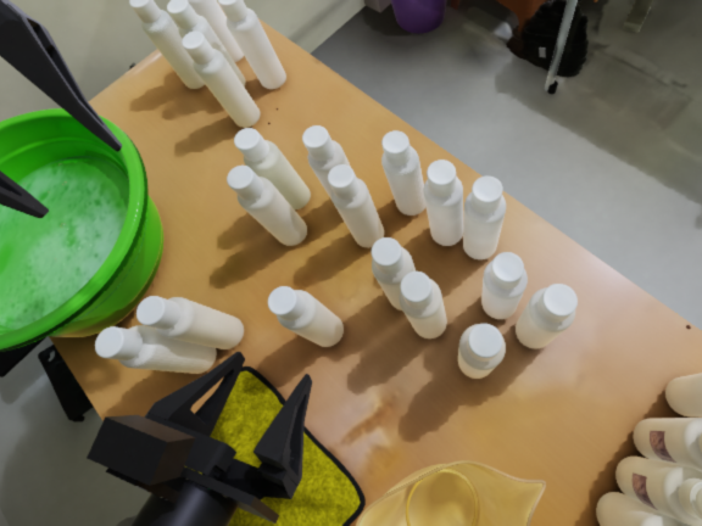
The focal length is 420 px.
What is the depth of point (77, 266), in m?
0.46
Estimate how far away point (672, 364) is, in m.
0.41
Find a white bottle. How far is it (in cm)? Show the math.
Position in the image: (544, 313)
Opposite edges: (530, 299), (562, 332)
Apparent span = √((562 - 530)² + (332 - 299)²) = 46 px
Physical span ≈ 3.6 cm
Depth = focal length · physical span / apparent span = 420 · 3.6 / 46 = 32.9 cm
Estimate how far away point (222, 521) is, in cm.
28.6
